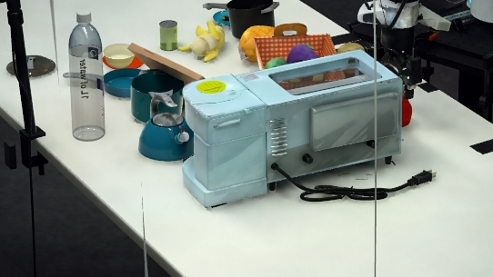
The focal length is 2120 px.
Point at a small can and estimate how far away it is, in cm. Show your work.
Location: (166, 34)
Opposite edges: (168, 20), (169, 50)
Apparent size = sqrt((169 - 168)**2 + (50 - 20)**2) = 30 px
Physical size ~ 7.4 cm
Depth = focal length * physical size / apparent size = 2120 * 7.4 / 30 = 522.9 cm
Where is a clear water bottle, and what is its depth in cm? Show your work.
Location: (88, 78)
Opposite edges: (84, 22), (88, 141)
Apparent size = sqrt((88 - 84)**2 + (141 - 22)**2) = 119 px
Physical size ~ 27.1 cm
Depth = focal length * physical size / apparent size = 2120 * 27.1 / 119 = 482.8 cm
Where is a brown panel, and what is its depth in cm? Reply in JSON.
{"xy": [151, 62], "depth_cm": 475.7}
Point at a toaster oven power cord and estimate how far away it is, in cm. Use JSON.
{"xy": [325, 190], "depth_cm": 436.9}
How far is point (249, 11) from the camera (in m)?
5.083
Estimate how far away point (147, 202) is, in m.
4.368
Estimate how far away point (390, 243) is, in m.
4.206
